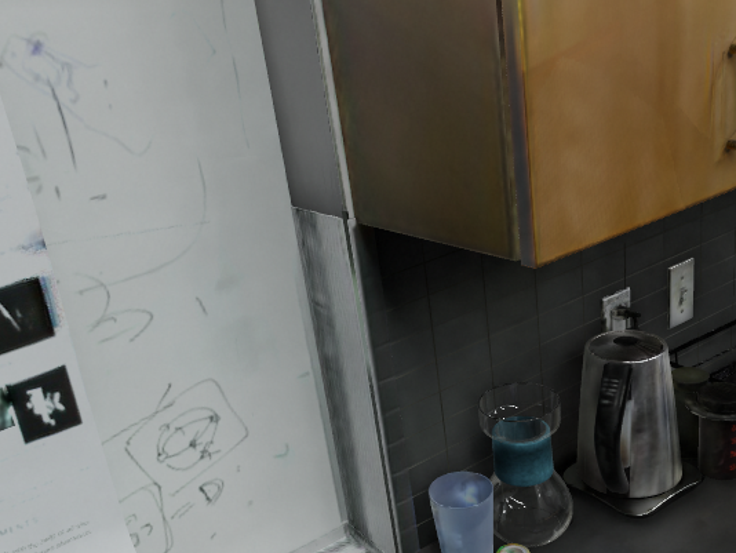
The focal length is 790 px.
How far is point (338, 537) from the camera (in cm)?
127.4
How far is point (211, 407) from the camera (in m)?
1.088
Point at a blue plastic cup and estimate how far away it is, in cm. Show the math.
Position in the image: (451, 493)
Edge pixels: (434, 522), (493, 522)
Size in the image = 493 - 434 = 59 px
True size ≈ 8.0 cm
Distance from the camera = focal length · true size / size in the image = 790 · 8.0 / 59 = 107.1 cm
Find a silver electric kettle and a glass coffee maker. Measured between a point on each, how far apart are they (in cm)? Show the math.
Silver electric kettle: pixel (648, 440), depth ≈ 114.0 cm
Glass coffee maker: pixel (521, 443), depth ≈ 106.5 cm
Gap across the image ≈ 20.0 cm
Depth gap = 114.0 - 106.5 = 7.5 cm
Straight-line distance = √(gap across the image² + depth gap²) = √(20.0² + 7.5²) = 21.4 cm
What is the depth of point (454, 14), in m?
0.705
